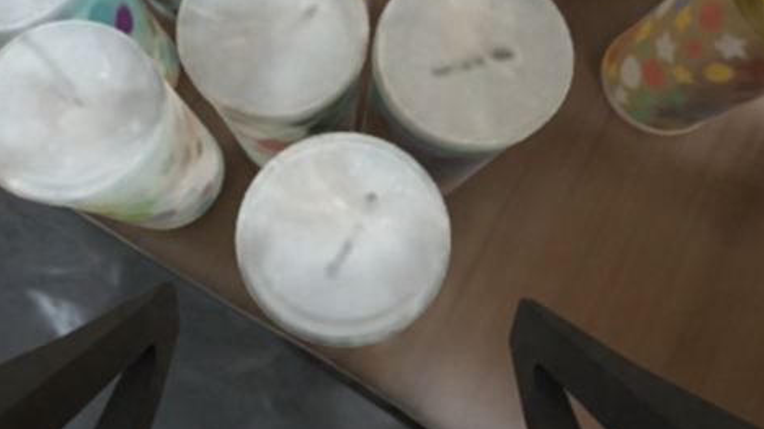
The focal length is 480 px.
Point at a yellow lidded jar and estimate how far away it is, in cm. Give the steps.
Location: (684, 90)
Opposite edges: (659, 4), (742, 105)
Apparent span = √((742 − 659)² + (105 − 4)²) = 131 px
True span ≈ 5.7 cm
Distance = focal length × true span ÷ apparent span = 480 × 5.7 ÷ 131 = 20.9 cm
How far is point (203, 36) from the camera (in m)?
0.15
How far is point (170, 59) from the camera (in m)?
0.24
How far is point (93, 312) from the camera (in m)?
0.22
